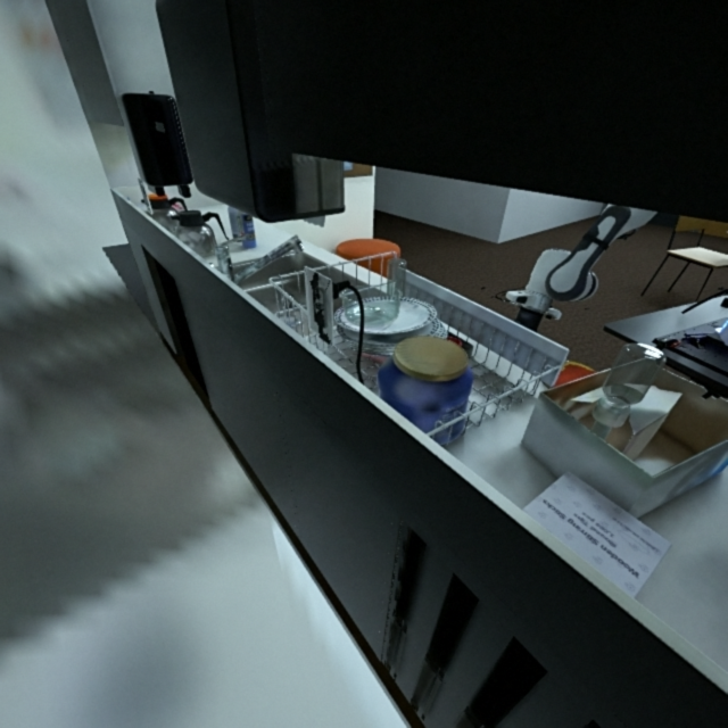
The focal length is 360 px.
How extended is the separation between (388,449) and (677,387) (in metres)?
0.588

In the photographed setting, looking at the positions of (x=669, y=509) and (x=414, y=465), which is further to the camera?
(x=669, y=509)

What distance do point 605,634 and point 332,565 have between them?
0.863 meters

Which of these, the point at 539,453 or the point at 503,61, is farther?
the point at 539,453

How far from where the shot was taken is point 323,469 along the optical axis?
84.0 cm

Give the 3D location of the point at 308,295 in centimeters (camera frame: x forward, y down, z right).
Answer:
(61.4, -11.8, -9.5)

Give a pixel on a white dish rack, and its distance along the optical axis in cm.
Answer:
(535, 354), 81.1 cm

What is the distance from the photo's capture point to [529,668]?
0.491 meters

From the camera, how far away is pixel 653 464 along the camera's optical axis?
0.656 meters

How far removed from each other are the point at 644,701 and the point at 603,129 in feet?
1.650

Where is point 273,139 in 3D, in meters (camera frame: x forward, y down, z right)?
(0.519, -0.326, -0.131)

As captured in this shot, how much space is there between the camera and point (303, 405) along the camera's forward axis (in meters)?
0.798

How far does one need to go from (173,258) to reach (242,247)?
1.310ft

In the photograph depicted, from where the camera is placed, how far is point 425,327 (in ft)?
2.994

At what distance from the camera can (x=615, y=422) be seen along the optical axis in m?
0.595

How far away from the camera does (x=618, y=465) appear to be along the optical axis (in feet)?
1.709

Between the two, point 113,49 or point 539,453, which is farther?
point 113,49

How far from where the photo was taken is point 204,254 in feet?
5.050
